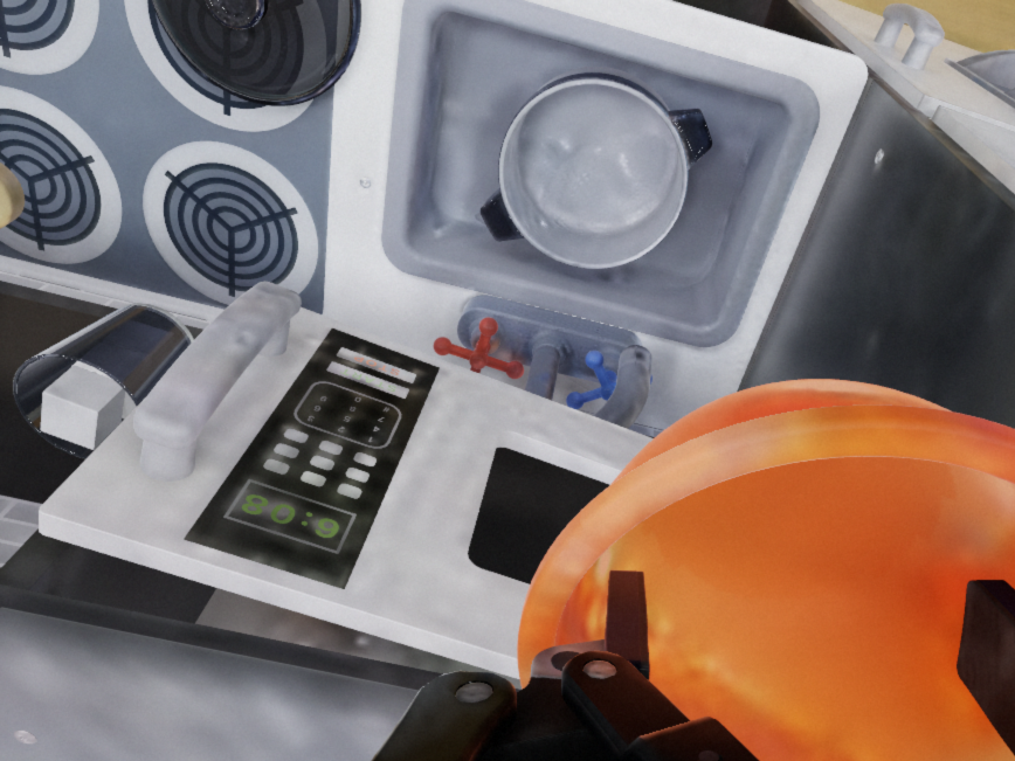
> Ignore everything else; how wide is the grey pot? Roughly is fine.
12cm.
> Give me the range from the camera to the faucet at (629, 388). Roughly is fine.
43cm.
> I need to know which of the grey pot and the microwave door at (304, 419) is farther from the camera.
The grey pot.
